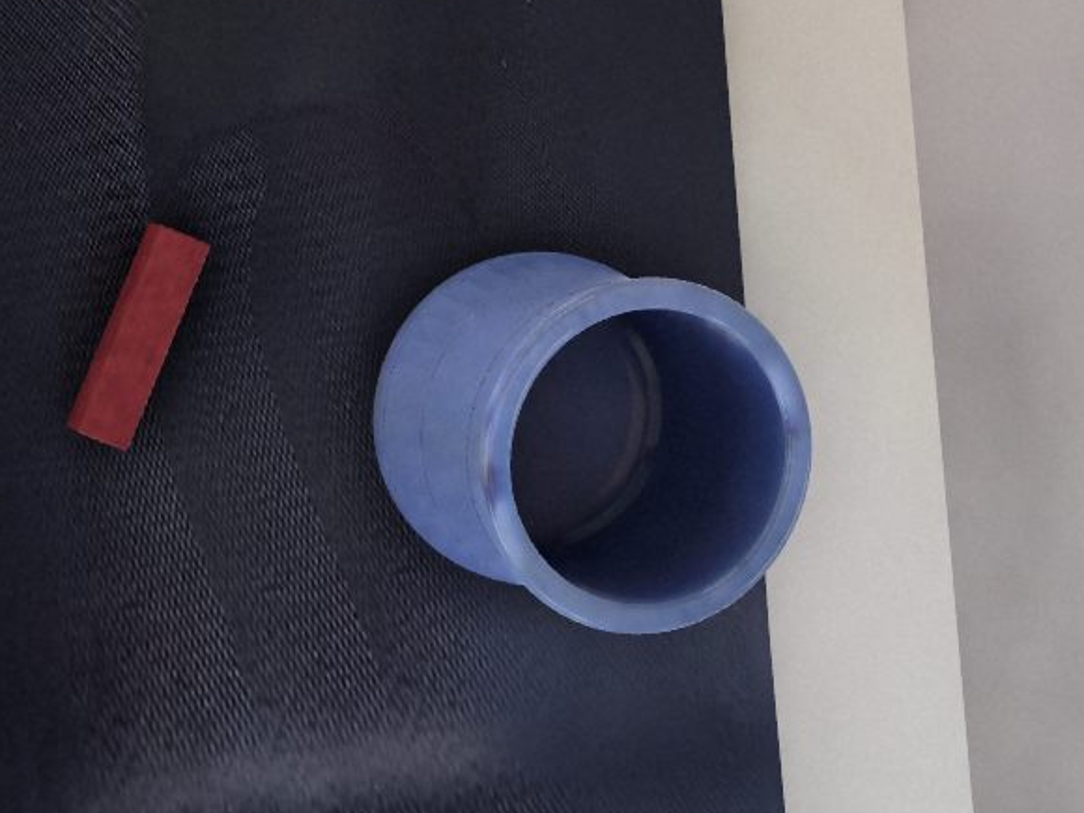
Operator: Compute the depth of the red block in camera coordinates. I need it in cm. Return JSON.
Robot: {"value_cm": 60.6}
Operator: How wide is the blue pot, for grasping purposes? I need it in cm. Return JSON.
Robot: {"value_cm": 6.4}
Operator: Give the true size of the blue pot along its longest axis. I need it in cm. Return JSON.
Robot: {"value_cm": 9.2}
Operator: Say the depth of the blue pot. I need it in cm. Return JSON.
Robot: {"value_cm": 57.1}
